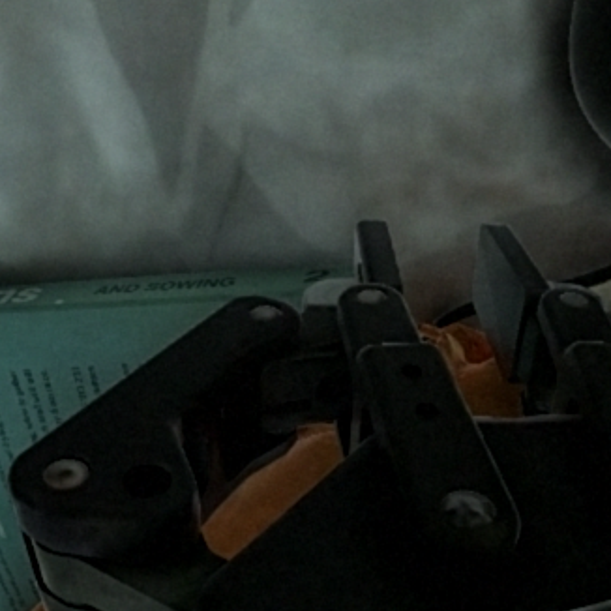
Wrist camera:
How far back from the surface at (x=207, y=486) is the surface at (x=253, y=177) along the optical axis? Answer in a sentence.
The extra depth of the surface at (x=253, y=177) over the surface at (x=207, y=486) is 0.095 metres.
What distance is the surface at (x=149, y=338) from the camera at? Tell me briefly.
The depth of the surface at (x=149, y=338) is 0.204 metres.
Find the depth of the surface at (x=268, y=132). Tell me briefly.
The scene depth at the surface at (x=268, y=132) is 0.195 metres.
